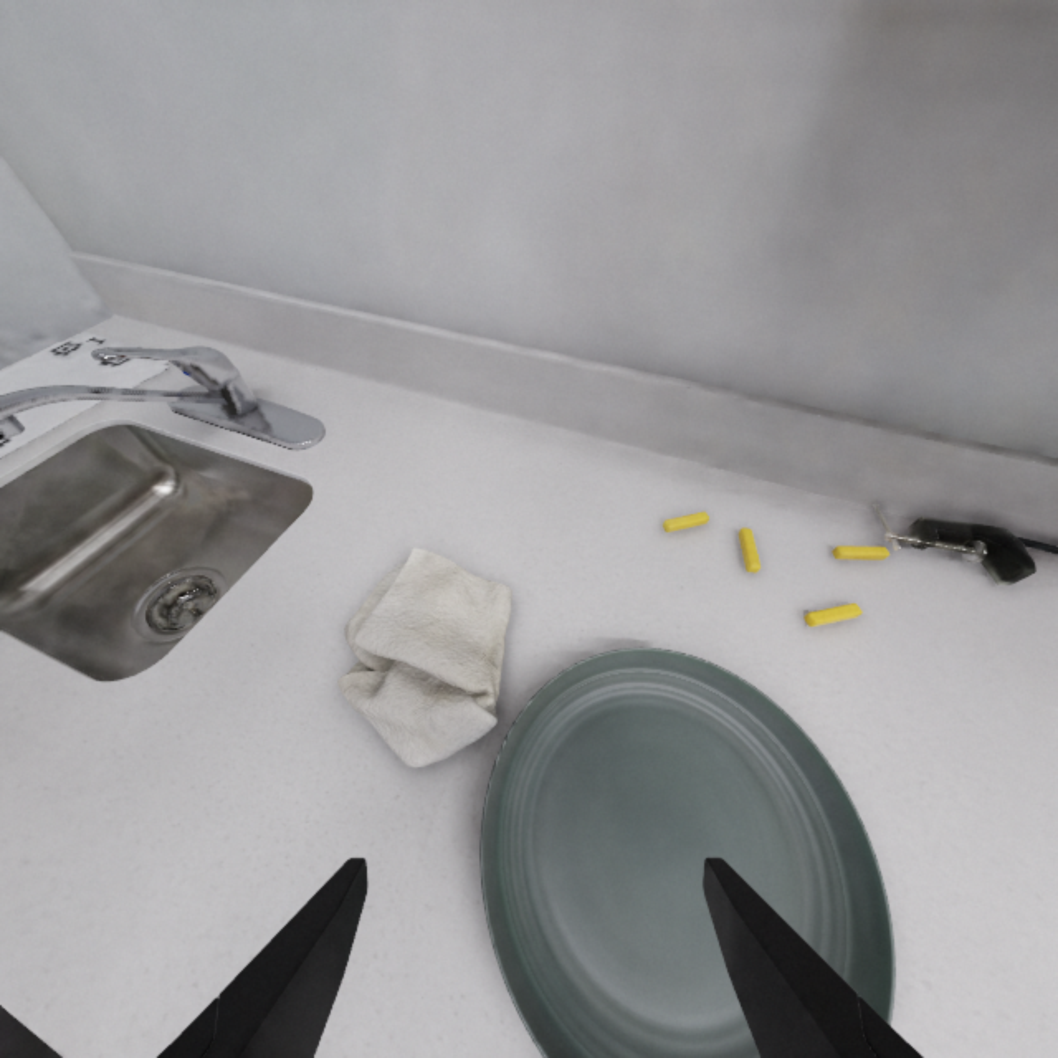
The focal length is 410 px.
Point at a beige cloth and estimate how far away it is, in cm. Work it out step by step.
Location: (447, 633)
Endpoints: (409, 766), (435, 553)
Apparent span = sqrt((435 - 409)^2 + (766 - 553)^2) = 215 px
Physical span: about 18.1 cm
Depth = focal length * physical span / apparent span = 410 * 18.1 / 215 = 34.5 cm
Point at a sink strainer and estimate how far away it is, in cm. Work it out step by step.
Location: (189, 599)
Endpoints: (168, 588), (198, 618)
Apparent span = sqrt((198 - 168)^2 + (618 - 588)^2) = 42 px
Physical span: about 5.9 cm
Depth = focal length * physical span / apparent span = 410 * 5.9 / 42 = 57.6 cm
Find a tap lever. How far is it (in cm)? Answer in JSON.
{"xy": [209, 376], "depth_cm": 49.3}
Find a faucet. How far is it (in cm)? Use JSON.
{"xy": [293, 432], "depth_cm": 53.8}
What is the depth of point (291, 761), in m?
0.318
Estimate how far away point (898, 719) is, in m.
0.341
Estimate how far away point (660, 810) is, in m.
0.296
